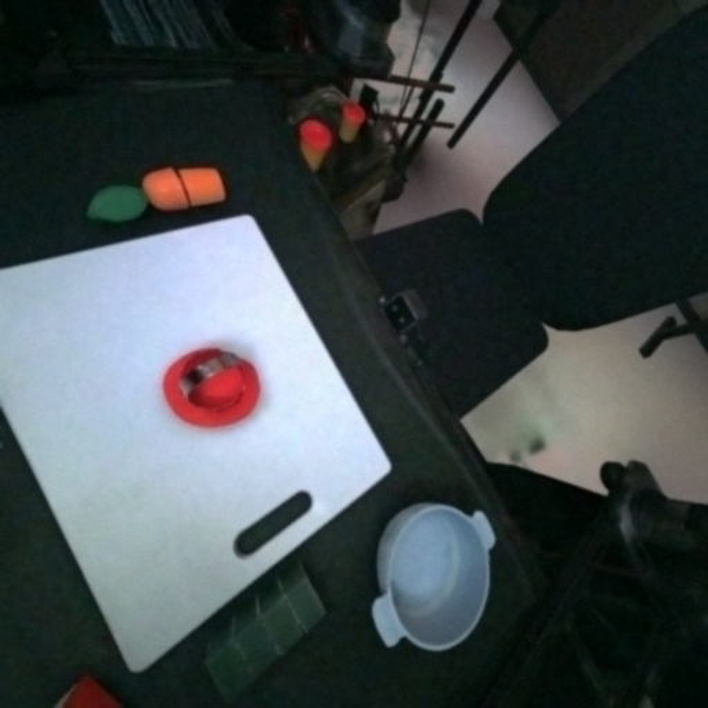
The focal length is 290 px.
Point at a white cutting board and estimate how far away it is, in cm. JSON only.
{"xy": [190, 492], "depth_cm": 26.5}
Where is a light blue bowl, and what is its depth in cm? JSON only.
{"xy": [448, 585], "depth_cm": 32.6}
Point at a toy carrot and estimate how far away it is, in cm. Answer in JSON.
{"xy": [169, 197], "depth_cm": 30.5}
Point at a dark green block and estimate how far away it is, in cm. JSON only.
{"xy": [262, 654], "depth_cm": 22.9}
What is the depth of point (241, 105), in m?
0.408
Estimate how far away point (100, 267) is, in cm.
28.6
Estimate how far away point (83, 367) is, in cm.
26.0
